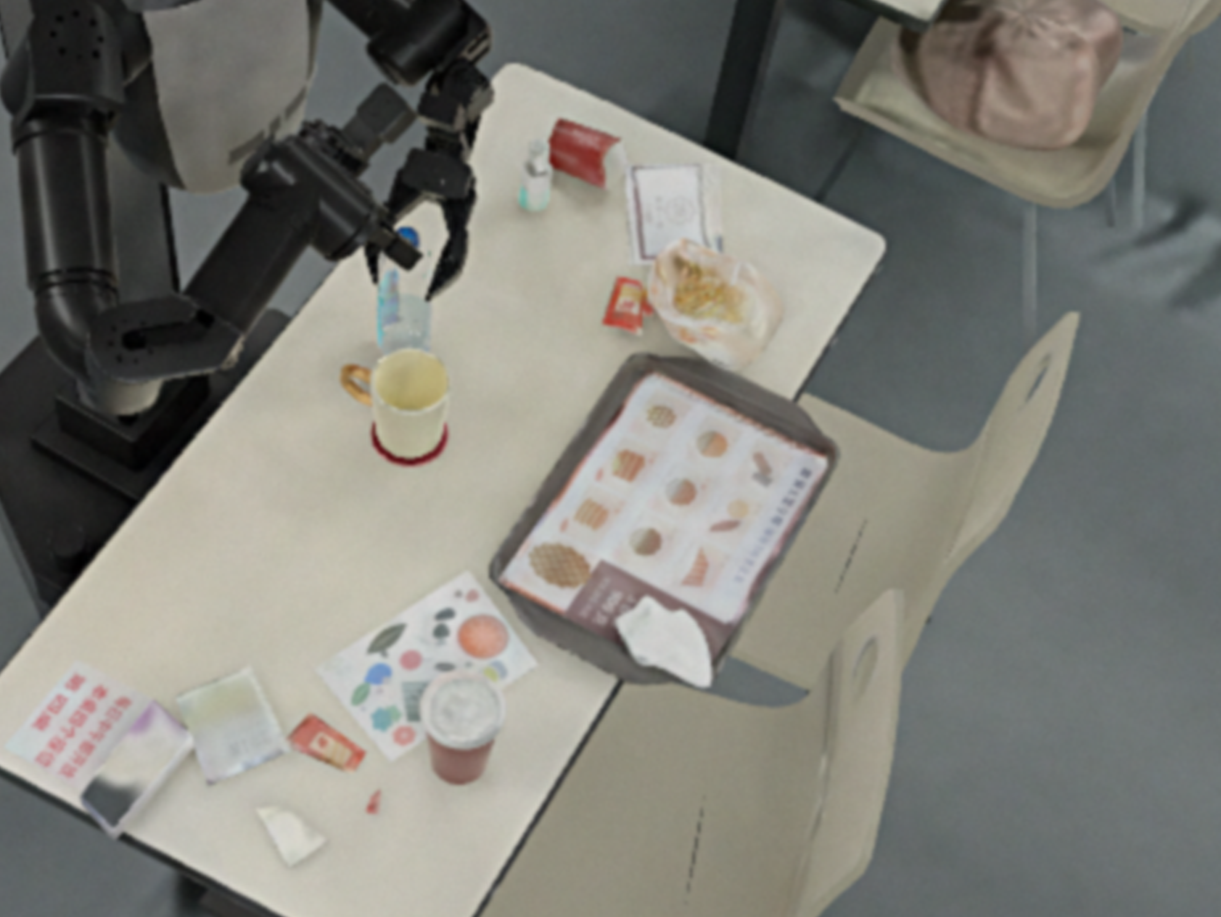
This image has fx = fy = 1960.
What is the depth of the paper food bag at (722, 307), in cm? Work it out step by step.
True span ≈ 17.9 cm
Endpoints: (652, 263), (771, 338)
Span in the image = √((771 − 652)² + (338 − 263)²) = 141 px
Distance = focal length × true span ÷ span in the image = 1960 × 17.9 ÷ 141 = 248.8 cm
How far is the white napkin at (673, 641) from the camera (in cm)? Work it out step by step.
True span ≈ 11.6 cm
Endpoints: (616, 618), (710, 656)
Span in the image = √((710 − 616)² + (656 − 618)²) = 101 px
Distance = focal length × true span ÷ span in the image = 1960 × 11.6 ÷ 101 = 225.1 cm
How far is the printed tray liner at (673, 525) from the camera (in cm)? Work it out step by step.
True span ≈ 25.8 cm
Endpoints: (576, 470), (763, 576)
Span in the image = √((763 − 576)² + (576 − 470)²) = 215 px
Distance = focal length × true span ÷ span in the image = 1960 × 25.8 ÷ 215 = 235.2 cm
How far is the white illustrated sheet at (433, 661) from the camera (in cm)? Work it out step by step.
True span ≈ 20.8 cm
Endpoints: (351, 715), (501, 617)
Span in the image = √((501 − 351)² + (715 − 617)²) = 179 px
Distance = focal length × true span ÷ span in the image = 1960 × 20.8 ÷ 179 = 227.8 cm
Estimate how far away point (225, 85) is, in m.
2.01
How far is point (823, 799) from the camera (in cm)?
222.9
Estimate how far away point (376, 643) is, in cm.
220.4
